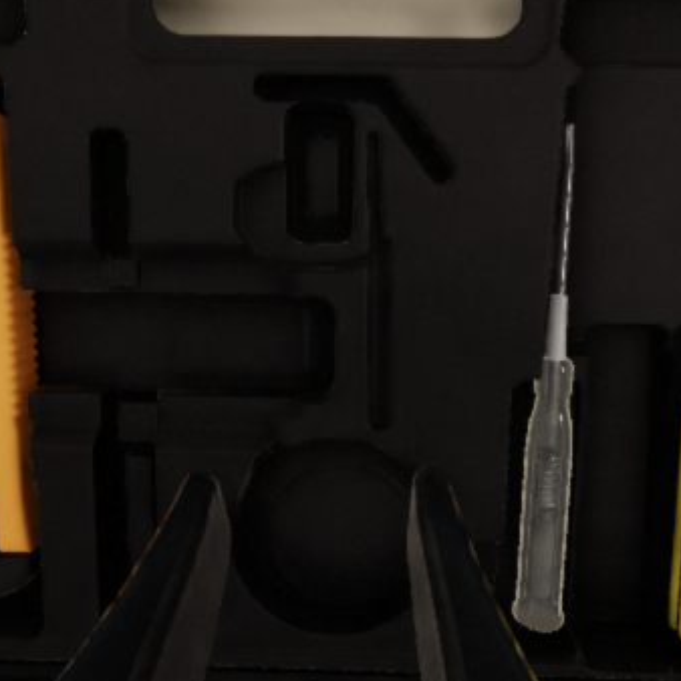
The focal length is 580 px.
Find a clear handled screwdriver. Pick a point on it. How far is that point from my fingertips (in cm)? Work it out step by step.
Where the fingertips would meet: pixel (319, 503), depth ≈ 11.1 cm
Clear handled screwdriver: pixel (538, 538), depth ≈ 16.0 cm
Ahead = object depth − fingertip depth = 16.0 − 11.1 = 4.9 cm
Right of the fingertips ≈ 5.7 cm
Down from the fingertips ≈ 2.7 cm
Total distance = √(ahead² + right² + down²) = √(4.9² + 5.7² + 2.7²) = 8.0 cm
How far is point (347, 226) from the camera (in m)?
0.161
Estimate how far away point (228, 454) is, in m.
0.160
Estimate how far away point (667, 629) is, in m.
0.184
